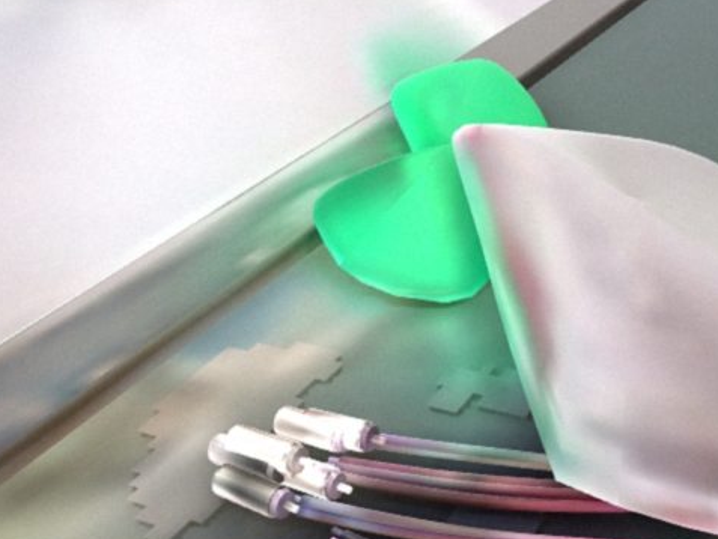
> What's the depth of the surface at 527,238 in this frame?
approx. 20.9 centimetres
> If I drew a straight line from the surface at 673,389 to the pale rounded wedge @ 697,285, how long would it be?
approx. 2.5 centimetres
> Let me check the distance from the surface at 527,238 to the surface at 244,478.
approx. 6.7 centimetres
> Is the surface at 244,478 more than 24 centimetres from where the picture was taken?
no
